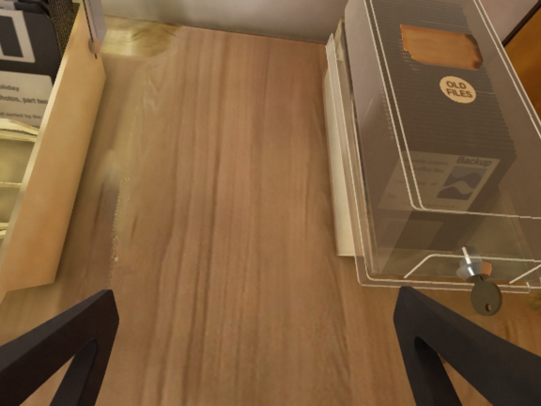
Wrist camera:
What offset, measured in the gripper's frame, separates the fingertips from the point at (57, 118), in inches? Digits only. Use signs: + is right and down and forward.
=> (-5, -1, 6)
the 3d offset from hand to the point at (474, 39) in hand frame
(in inches) Digits only. Positive means right and down and forward.
=> (7, -3, 8)
If the hand keeps moving straight where it points, how far until the fingertips are level with the closed disk box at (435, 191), in inches? Digits only.
=> 4
Which direction, left or right, aligns the end effector with the closed disk box?
=> right
